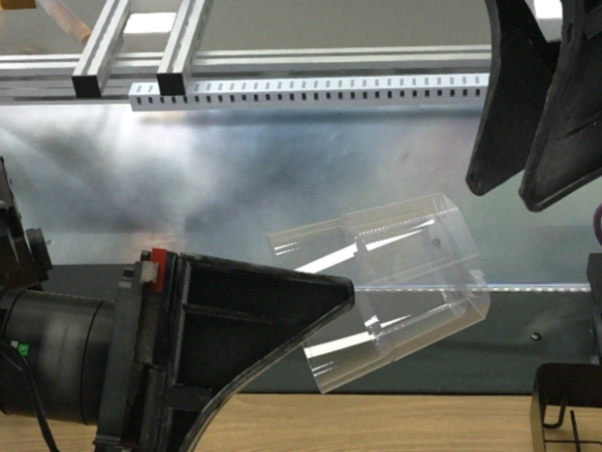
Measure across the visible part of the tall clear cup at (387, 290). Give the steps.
True size ≈ 7.4 cm
Opposite edges: (360, 210), (409, 353)
Size in pixels = √((409 - 360)² + (353 - 210)²) = 151 px
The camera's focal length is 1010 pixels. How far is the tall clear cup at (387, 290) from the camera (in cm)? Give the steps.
Distance = focal length · true size / size in pixels = 1010 · 7.4 / 151 = 49.5 cm
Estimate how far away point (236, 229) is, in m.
1.05
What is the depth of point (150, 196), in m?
1.11
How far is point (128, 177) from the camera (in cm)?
113.9
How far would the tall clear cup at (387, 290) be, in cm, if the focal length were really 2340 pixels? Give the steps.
Distance = focal length · true size / size in pixels = 2340 · 7.4 / 151 = 114.7 cm
